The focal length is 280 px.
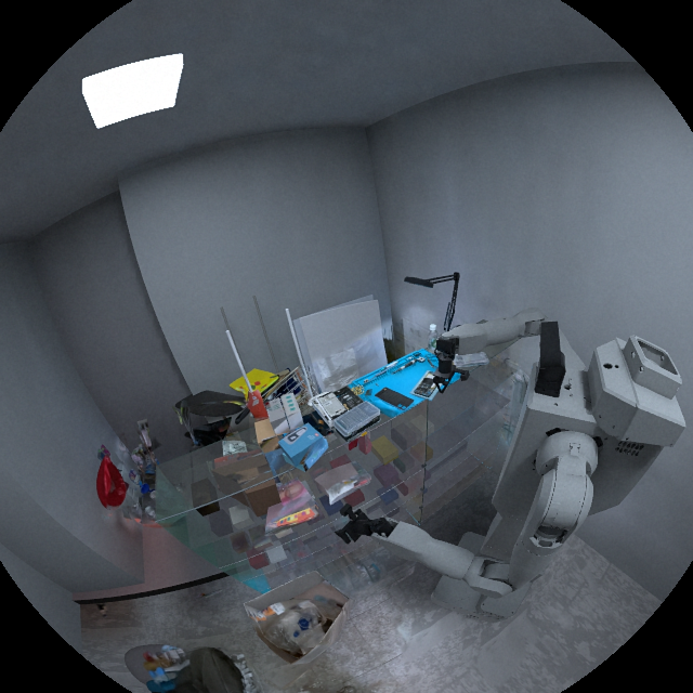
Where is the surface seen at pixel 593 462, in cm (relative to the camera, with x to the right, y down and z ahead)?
(52.2, 24.5, 39.1)

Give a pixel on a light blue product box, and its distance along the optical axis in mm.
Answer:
(302, 446), 885 mm

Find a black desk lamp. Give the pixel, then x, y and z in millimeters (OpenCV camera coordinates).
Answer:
(416, 279), at (285, -272, 1101)

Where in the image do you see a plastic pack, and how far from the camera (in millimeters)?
(344, 482), 1065 millimeters

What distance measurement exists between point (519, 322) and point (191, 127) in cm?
188.4

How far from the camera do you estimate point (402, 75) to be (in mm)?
888

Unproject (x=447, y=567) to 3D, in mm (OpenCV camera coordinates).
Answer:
(297, 649, 605)

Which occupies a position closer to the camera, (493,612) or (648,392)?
(648,392)

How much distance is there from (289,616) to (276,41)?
2717 millimetres

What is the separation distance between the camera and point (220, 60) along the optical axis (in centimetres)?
52.9

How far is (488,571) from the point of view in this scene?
0.56 m

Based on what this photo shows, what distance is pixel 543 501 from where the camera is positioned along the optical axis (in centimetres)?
37.7

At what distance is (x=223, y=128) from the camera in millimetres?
1209

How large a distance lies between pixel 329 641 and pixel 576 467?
171.0 centimetres

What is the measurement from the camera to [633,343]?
370 millimetres

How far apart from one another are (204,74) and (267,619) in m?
2.70

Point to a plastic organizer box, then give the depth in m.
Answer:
(368,419), 1.018 m

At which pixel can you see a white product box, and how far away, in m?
(287, 404), 1.033 m

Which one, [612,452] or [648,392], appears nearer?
[648,392]

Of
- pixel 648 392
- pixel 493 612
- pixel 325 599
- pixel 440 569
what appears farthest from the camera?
pixel 325 599

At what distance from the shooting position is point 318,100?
3.725 feet

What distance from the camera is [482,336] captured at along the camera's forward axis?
0.98 meters

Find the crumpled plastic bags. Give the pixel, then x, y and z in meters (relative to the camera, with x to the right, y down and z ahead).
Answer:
(272,620), at (-0.447, 1.654, 1.068)
